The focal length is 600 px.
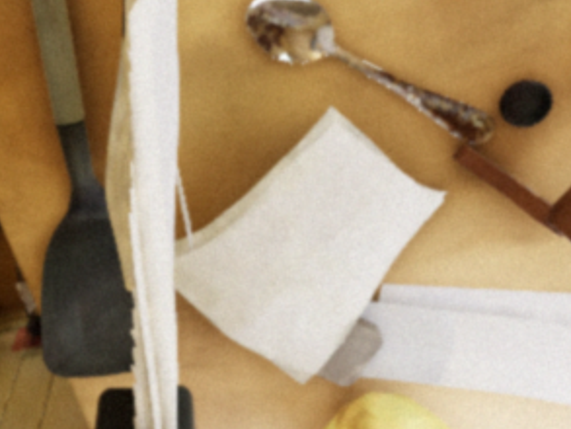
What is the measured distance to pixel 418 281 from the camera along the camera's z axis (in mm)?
486

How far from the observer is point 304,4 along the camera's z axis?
0.368 metres

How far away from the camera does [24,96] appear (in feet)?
1.206

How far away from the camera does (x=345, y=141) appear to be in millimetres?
345

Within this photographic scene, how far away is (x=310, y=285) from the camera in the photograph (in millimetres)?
413

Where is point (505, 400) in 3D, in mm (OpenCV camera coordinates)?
(167, 142, 552)

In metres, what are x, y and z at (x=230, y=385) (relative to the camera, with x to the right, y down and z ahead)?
(-0.047, 0.133, 0.505)

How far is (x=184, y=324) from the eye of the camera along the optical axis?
0.471 m

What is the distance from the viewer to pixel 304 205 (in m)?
0.371

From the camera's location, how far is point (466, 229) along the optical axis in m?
0.471

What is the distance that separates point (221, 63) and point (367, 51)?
0.094 meters
